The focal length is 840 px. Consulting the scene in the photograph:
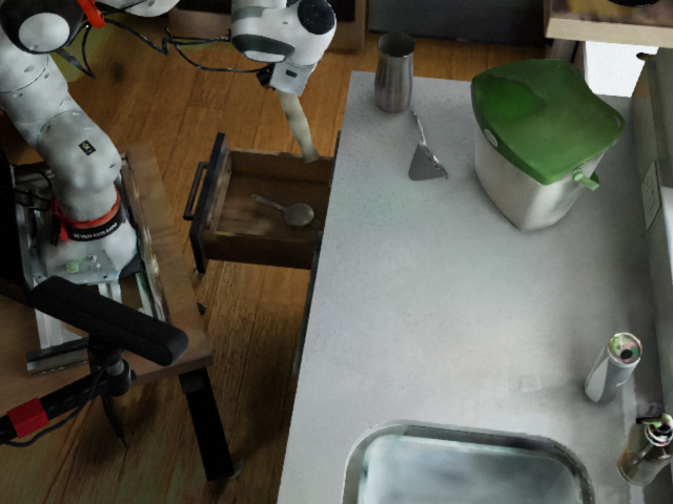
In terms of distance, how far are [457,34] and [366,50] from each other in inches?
14.38

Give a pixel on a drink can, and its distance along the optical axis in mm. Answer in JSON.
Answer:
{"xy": [611, 375], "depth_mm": 1321}

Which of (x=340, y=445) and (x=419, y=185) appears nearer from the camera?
(x=340, y=445)

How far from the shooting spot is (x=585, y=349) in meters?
1.474

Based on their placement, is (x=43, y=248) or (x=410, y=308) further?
(x=43, y=248)

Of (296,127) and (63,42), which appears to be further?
(296,127)

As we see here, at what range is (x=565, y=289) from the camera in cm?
154.7

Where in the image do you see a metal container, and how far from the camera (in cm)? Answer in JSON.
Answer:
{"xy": [388, 101], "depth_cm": 177.5}

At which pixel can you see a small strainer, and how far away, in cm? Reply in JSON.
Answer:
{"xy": [298, 211], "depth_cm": 199.9}

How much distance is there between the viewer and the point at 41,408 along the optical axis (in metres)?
0.891

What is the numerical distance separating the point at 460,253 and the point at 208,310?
3.891 ft

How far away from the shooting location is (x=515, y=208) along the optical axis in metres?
1.579

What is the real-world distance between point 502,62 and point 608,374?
213.9 centimetres

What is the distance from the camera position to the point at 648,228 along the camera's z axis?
5.254 ft

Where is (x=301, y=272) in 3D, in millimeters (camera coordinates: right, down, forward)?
(-112, 65, 2665)

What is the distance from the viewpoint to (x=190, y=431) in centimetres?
235.3

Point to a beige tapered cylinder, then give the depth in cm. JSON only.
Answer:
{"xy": [300, 131], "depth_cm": 176.8}

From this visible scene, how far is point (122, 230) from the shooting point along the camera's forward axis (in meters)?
1.690

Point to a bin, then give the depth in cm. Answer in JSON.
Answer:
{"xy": [534, 188], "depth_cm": 147.8}

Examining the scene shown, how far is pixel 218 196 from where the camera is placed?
77.13 inches

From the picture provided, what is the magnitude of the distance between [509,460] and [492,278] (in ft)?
1.106

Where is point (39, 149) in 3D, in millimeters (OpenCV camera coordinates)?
(-518, -179, 1465)

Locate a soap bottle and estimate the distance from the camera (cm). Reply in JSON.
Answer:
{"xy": [654, 439], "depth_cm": 121.9}
